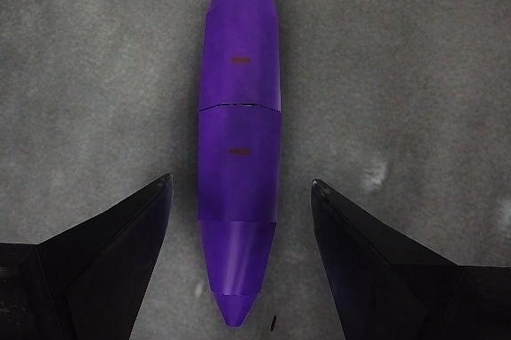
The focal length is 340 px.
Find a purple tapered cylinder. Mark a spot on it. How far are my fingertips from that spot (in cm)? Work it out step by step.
Where the fingertips would meet: pixel (240, 187), depth ≈ 13.4 cm
Purple tapered cylinder: pixel (232, 201), depth ≈ 12.6 cm
Ahead = object depth - fingertip depth = 12.6 - 13.4 = -0.8 cm
Right of the fingertips ≈ -0.3 cm
Down from the fingertips ≈ 0.4 cm
Straight-line distance = √(ahead² + right² + down²) = √((-0.8)² + (-0.3)² + 0.4²) = 0.9 cm
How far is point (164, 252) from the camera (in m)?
0.157
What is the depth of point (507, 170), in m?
0.158
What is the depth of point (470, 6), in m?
0.170
